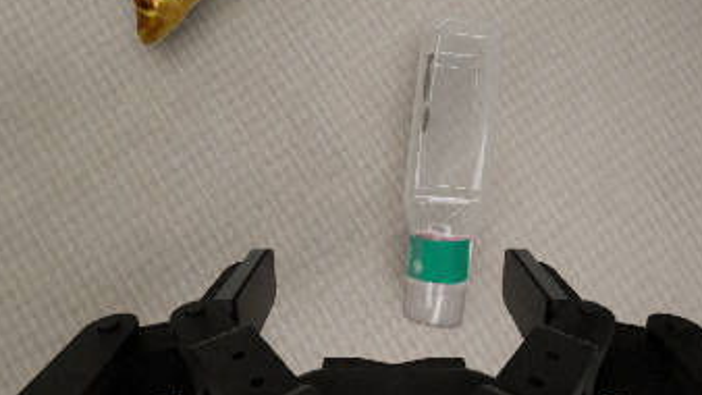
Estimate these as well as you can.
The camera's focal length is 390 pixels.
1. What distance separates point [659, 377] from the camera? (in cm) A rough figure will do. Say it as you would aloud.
Nine centimetres
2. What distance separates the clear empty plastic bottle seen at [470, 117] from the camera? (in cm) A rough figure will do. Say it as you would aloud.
Twenty-five centimetres
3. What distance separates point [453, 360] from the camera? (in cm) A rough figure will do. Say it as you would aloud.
Nine centimetres
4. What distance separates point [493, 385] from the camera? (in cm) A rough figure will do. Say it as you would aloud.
Seven centimetres
